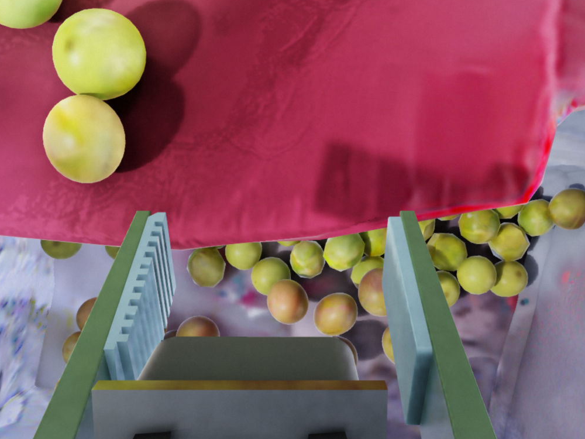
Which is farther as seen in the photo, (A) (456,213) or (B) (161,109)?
(B) (161,109)

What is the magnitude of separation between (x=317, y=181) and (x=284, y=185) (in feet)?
0.04

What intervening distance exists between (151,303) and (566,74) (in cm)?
13.1

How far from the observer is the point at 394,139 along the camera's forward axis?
200 mm

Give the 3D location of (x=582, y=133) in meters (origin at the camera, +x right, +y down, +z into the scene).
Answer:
(0.124, -0.037, 0.273)

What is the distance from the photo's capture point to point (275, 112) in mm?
225

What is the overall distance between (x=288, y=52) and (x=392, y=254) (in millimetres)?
106

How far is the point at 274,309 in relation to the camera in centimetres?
50.4

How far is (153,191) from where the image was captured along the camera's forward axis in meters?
0.24

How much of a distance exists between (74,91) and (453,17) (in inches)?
5.25

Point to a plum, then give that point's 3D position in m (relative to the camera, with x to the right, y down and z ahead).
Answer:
(89, 156), at (-0.070, -0.022, 0.219)

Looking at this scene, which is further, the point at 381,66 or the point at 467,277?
the point at 467,277

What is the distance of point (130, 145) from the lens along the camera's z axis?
9.77 inches

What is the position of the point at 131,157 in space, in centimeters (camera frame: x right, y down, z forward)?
(-6.2, -2.4, 24.8)

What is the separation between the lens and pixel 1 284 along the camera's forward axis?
0.50 m

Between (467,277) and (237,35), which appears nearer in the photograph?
(237,35)

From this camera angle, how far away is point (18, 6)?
223 millimetres

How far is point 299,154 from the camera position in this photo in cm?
21.4
